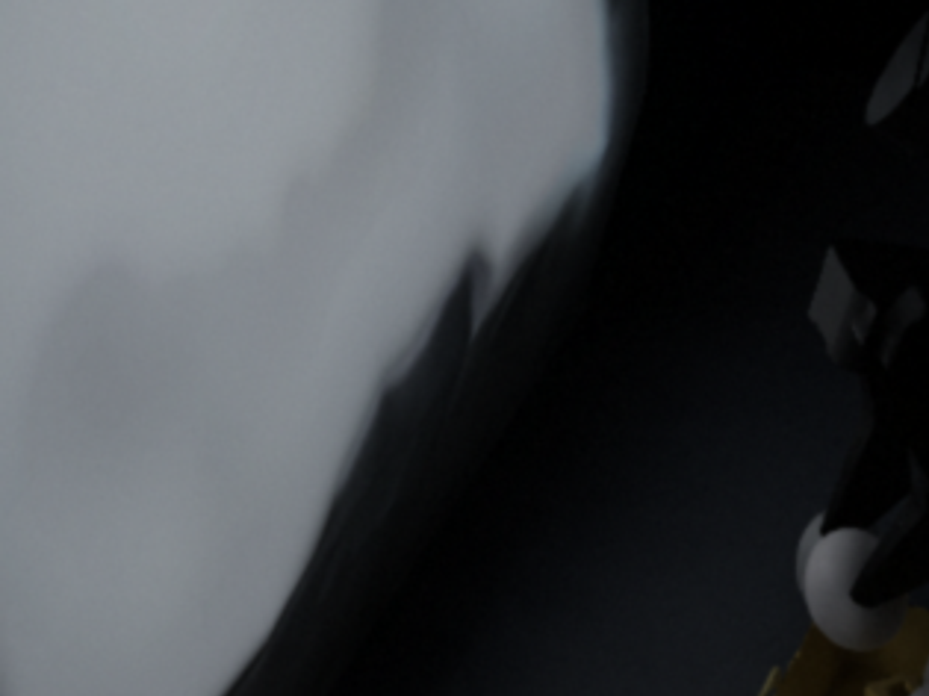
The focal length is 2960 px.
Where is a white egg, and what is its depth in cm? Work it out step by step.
Pixel: (844, 558)
Edge pixels: (823, 536), (880, 645)
Size in the image = √((880 − 823)² + (645 − 536)²) = 123 px
Physical size ≈ 5.0 cm
Distance from the camera = focal length × physical size ÷ size in the image = 2960 × 5.0 ÷ 123 = 120.3 cm
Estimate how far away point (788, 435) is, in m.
1.356
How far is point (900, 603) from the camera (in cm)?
116.0
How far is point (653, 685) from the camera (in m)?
1.225
